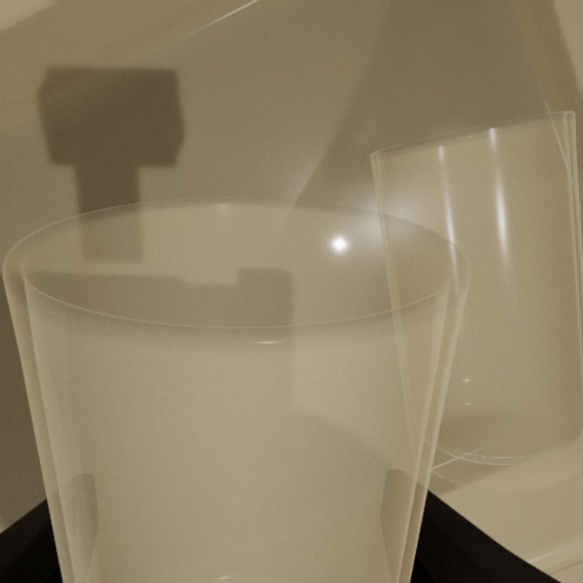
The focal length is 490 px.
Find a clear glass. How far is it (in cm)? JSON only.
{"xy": [226, 320], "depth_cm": 10.8}
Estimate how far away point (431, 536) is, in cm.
8.0
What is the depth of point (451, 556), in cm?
7.3
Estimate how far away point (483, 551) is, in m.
0.070
